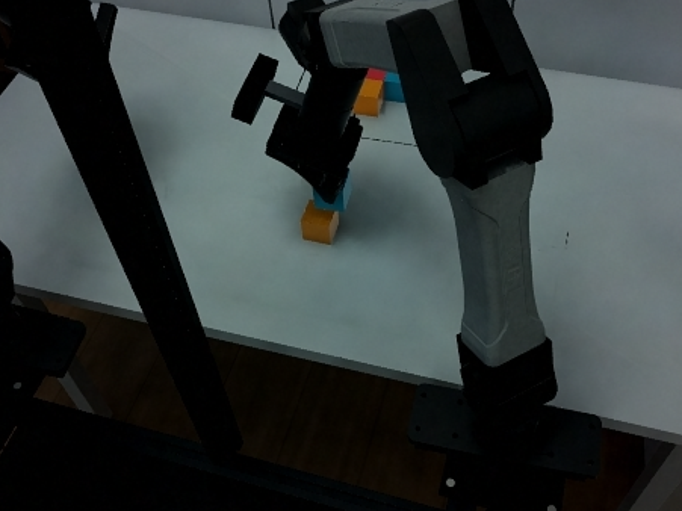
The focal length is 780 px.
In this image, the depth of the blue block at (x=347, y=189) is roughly 99.6 centimeters.
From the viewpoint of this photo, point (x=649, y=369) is 92.1 centimeters away.
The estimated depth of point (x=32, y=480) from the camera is 87.2 centimeters.
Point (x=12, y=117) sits 124.5 centimeters from the camera.
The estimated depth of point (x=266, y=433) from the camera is 170.4 centimeters.
